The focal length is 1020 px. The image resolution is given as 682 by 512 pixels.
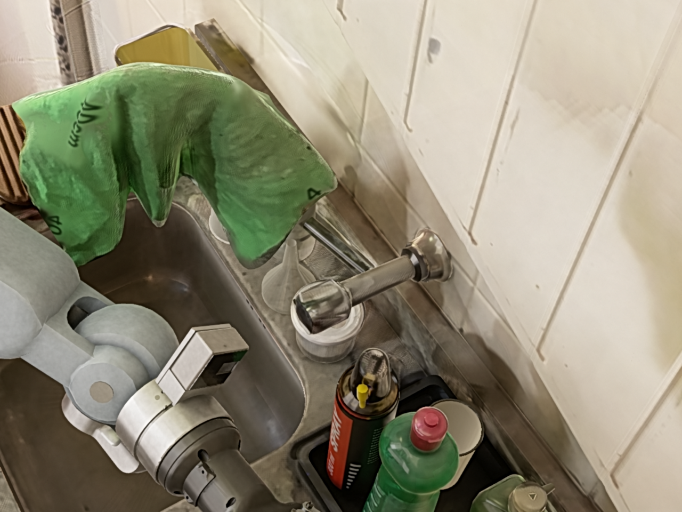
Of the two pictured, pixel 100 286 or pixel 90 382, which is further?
pixel 100 286

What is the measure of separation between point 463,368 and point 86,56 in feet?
3.764

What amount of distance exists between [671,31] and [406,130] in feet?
1.069

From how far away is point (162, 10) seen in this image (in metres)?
1.516

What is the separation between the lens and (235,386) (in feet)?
4.350

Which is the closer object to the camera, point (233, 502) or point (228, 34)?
point (233, 502)

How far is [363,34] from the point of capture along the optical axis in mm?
847

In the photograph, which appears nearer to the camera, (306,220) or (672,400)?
(672,400)

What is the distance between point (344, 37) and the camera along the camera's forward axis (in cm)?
87.7

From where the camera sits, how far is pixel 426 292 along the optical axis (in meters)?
1.107

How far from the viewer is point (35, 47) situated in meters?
2.002

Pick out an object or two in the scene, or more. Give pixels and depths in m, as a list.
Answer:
- green cloth (107,118): 0.870 m
- steel tap (423,258): 1.025 m

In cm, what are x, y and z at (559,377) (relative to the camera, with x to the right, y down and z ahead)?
(17.1, 9.5, 79.6)

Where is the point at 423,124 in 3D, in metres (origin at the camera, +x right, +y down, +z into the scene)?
(0.067, -0.106, 0.819)

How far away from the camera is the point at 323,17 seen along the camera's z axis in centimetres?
105.8

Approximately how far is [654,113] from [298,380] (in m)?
0.681

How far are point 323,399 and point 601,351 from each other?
0.435m

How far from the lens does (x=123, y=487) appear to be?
1249 mm
